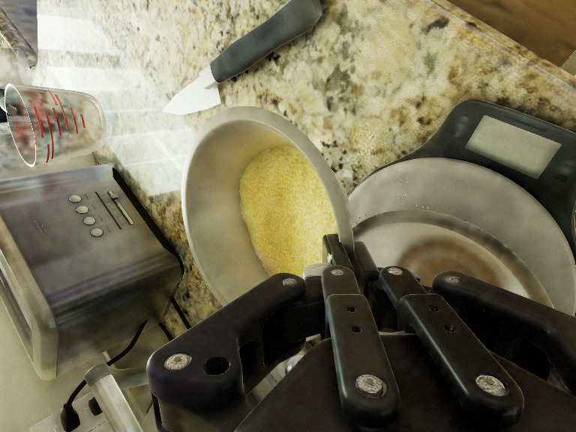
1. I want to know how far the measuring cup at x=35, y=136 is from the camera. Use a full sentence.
The range from the camera to the measuring cup at x=35, y=136 is 49.7 centimeters.
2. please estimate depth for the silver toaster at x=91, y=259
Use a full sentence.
The depth of the silver toaster at x=91, y=259 is 47.2 centimeters.
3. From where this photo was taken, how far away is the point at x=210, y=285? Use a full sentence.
The point at x=210, y=285 is at a depth of 24.3 centimeters.
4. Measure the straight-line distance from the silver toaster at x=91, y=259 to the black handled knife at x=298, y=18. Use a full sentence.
The real-world distance between the silver toaster at x=91, y=259 and the black handled knife at x=298, y=18 is approximately 39.3 centimeters.
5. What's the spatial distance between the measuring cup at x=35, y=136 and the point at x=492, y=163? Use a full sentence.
The estimated distance from the point at x=492, y=163 to the measuring cup at x=35, y=136 is 56.0 centimeters.
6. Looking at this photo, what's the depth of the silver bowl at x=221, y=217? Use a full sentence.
The image puts the silver bowl at x=221, y=217 at a depth of 25.2 centimeters.
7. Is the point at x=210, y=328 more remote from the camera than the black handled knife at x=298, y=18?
No
